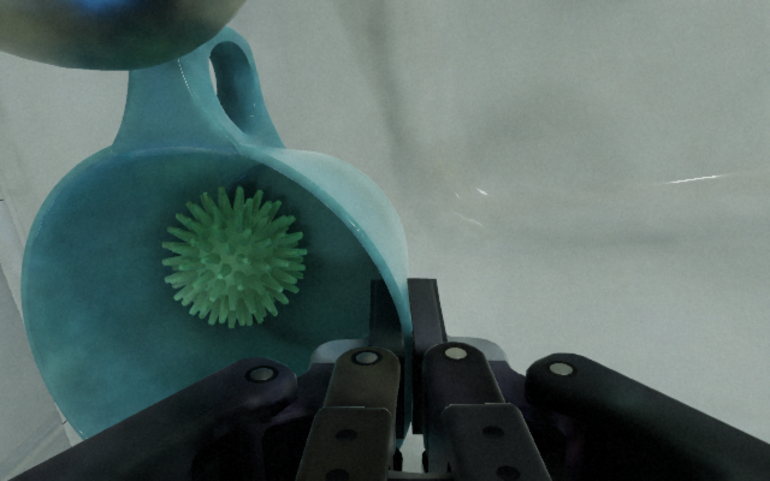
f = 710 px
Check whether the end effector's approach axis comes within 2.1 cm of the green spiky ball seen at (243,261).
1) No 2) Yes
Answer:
1
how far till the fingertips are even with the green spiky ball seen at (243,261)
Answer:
0.4 in
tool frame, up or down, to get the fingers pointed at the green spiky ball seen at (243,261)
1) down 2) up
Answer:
2
